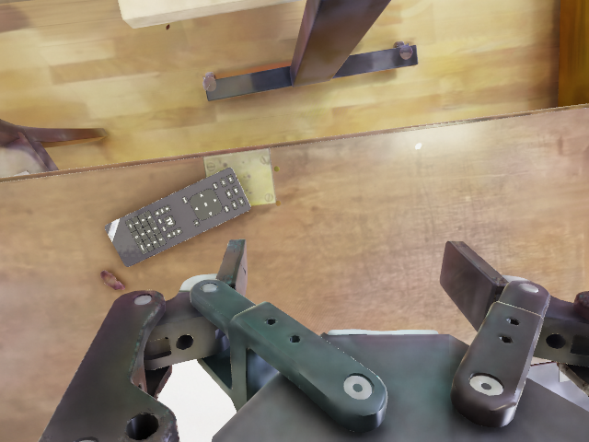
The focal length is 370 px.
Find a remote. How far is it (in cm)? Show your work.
Position in the image: (159, 219)
Endpoints: (115, 247), (241, 187)
Size in pixels = √((241 - 115)² + (247 - 187)²) = 140 px
Physical size ≈ 16.0 cm
Distance = focal length · physical size / size in pixels = 370 · 16.0 / 140 = 42.3 cm
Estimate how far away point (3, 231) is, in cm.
44.0
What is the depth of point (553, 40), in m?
1.228
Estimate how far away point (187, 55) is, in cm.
115.7
